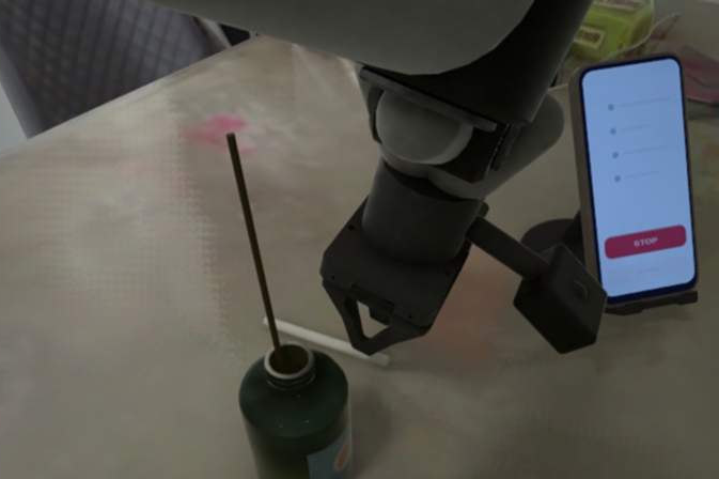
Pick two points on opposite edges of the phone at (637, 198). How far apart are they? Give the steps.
Physical span: about 16.8 cm
Opposite edges: (623, 57), (648, 301)
Span in the image = sqrt((648 - 623)^2 + (301 - 57)^2) = 245 px
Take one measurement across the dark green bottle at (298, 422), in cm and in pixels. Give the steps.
Physical span: about 5.7 cm
Opposite edges: (244, 427), (350, 418)
Span in the image = sqrt((350 - 244)^2 + (427 - 418)^2) = 106 px
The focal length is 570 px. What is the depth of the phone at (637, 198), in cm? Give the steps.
Distance = focal length * physical span / span in the image = 570 * 16.8 / 245 = 39.1 cm
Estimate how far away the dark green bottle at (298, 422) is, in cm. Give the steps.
Distance = focal length * physical span / span in the image = 570 * 5.7 / 106 = 30.7 cm
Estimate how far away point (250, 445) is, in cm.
32.4
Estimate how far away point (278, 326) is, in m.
0.448
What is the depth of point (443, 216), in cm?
27.6
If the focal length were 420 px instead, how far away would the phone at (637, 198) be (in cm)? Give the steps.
Distance = focal length * physical span / span in the image = 420 * 16.8 / 245 = 28.8 cm
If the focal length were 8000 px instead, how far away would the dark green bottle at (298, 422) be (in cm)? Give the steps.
Distance = focal length * physical span / span in the image = 8000 * 5.7 / 106 = 430.2 cm
